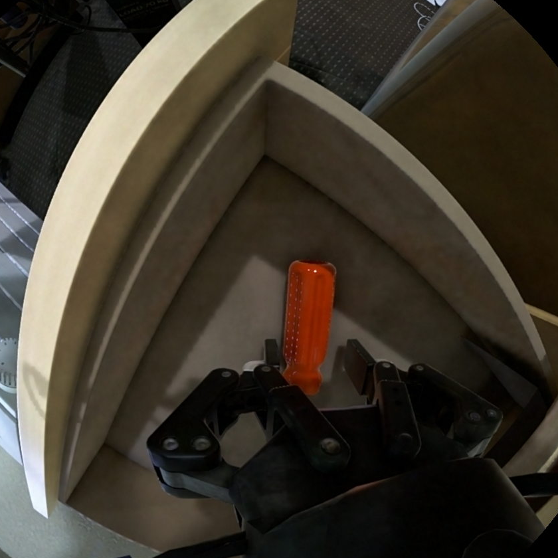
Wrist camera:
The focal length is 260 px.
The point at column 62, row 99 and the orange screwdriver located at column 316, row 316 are 1.134m apart.
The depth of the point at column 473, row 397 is 0.084m.
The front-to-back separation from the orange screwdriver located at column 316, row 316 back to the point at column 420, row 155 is 0.075m.
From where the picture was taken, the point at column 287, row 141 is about 0.112m away.
